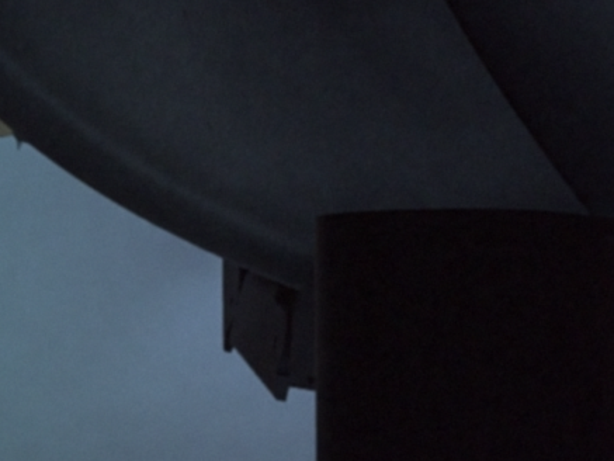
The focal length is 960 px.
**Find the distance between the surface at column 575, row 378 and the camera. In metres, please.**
Roughly 0.039 m from the viewpoint.

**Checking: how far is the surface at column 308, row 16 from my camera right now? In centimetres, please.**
It's about 14.9 cm away.

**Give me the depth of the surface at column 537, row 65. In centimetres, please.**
12.0 cm, roughly.

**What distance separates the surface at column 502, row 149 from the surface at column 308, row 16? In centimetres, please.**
Straight line: 4.0 cm.

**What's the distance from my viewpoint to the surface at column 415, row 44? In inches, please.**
About 6.1 in.

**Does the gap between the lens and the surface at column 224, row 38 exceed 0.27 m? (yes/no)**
No

